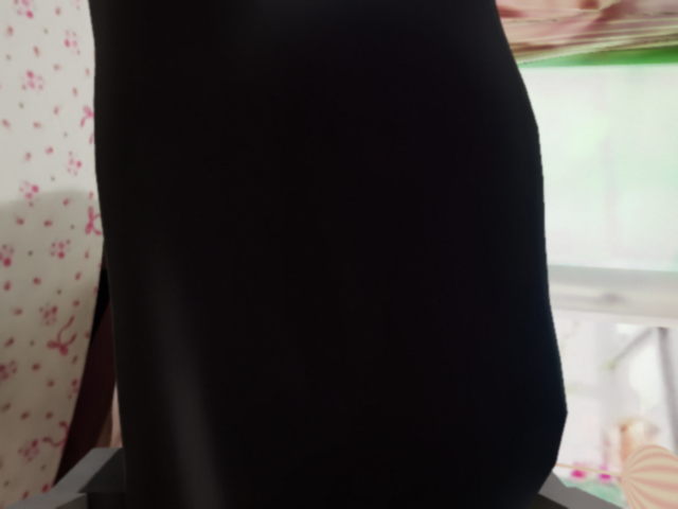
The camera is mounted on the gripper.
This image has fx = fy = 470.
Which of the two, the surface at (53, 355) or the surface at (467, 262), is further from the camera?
the surface at (53, 355)
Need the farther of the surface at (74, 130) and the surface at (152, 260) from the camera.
the surface at (74, 130)
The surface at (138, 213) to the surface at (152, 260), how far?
roughly 6mm
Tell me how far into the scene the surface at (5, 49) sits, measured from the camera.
roughly 306mm
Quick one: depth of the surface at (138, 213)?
roughly 61mm
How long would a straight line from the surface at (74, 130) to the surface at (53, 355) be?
roughly 174mm
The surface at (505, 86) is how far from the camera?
roughly 53mm
